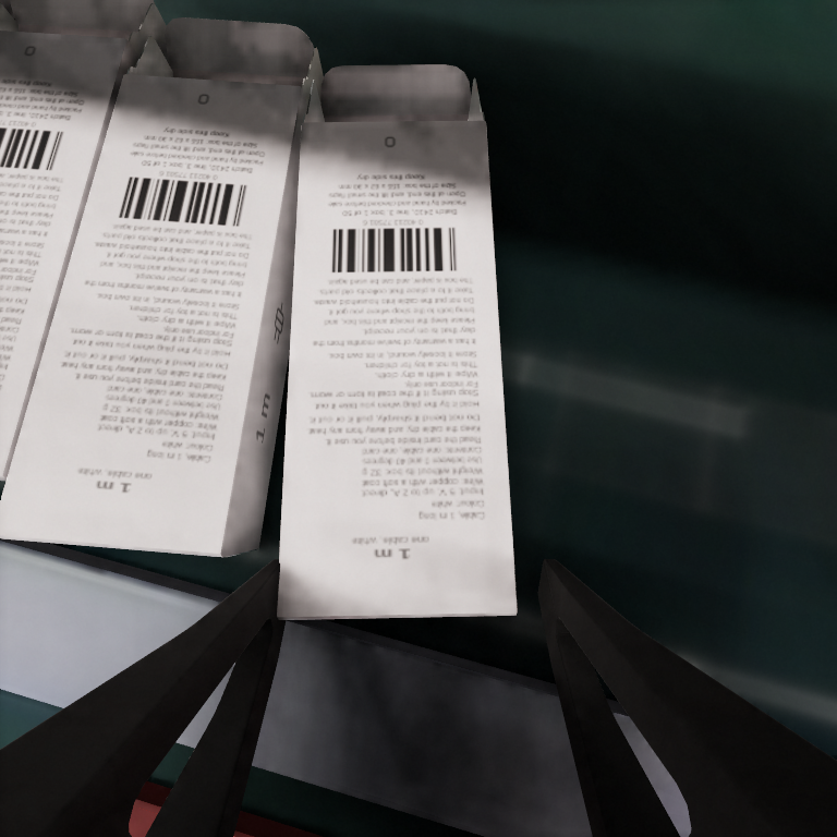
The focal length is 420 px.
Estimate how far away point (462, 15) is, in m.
0.19
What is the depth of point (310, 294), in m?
0.13
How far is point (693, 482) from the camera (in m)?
0.14
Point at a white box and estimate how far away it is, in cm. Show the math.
Position in the image: (391, 332)
Edges: (290, 343), (500, 339)
Apparent size = sqrt((500 - 290)^2 + (343 - 339)^2) = 210 px
Real size ≈ 6.2 cm
Distance = focal length * real size / apparent size = 420 * 6.2 / 210 = 12.4 cm
